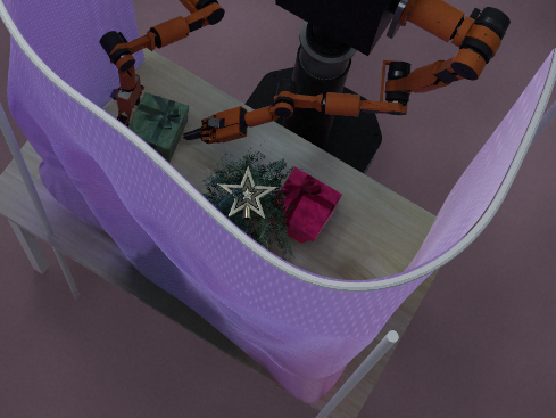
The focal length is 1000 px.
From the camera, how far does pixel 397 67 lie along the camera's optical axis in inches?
105.40

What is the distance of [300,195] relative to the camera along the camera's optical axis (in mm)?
2839

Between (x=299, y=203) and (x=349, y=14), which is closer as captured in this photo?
(x=349, y=14)

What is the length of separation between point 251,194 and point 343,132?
909 millimetres

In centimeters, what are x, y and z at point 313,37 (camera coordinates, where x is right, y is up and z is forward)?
(9.5, 46.3, 268.3)

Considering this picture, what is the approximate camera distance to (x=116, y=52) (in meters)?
2.57

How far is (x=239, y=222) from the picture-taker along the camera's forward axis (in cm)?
258.9

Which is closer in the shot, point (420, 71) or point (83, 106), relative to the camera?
point (83, 106)

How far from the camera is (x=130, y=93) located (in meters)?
2.71

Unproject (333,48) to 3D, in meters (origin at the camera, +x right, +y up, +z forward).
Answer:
(0.150, 0.431, 2.676)

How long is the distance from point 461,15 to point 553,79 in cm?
52.0

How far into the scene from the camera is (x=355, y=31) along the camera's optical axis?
8.058ft

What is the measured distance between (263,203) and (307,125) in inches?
20.24

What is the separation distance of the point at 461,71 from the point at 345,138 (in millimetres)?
1060

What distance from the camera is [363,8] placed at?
2.35 meters

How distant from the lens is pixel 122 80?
264.1 cm

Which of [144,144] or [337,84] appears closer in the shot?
[144,144]

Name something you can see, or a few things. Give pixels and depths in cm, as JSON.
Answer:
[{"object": "star tree topper", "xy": [260, 212], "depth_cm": 254.8}]
